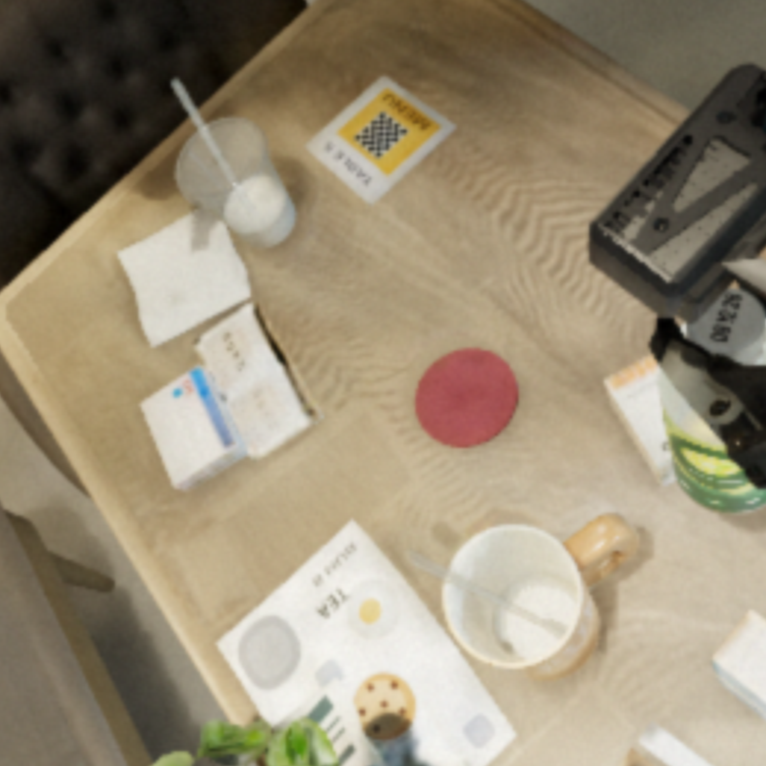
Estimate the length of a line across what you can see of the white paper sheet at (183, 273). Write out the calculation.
Real span: about 11.6 cm
Endpoints: (135, 298), (235, 248)
Span in the image = sqrt((235 - 135)^2 + (298 - 248)^2) = 112 px
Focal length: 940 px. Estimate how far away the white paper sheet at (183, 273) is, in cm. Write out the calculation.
Distance from the camera = focal length * real span / span in the image = 940 * 11.6 / 112 = 97.4 cm
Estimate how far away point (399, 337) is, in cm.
84.3
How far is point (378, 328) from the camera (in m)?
0.85
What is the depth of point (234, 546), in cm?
82.5
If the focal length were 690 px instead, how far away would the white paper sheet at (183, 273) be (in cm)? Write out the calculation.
Distance from the camera = focal length * real span / span in the image = 690 * 11.6 / 112 = 71.5 cm
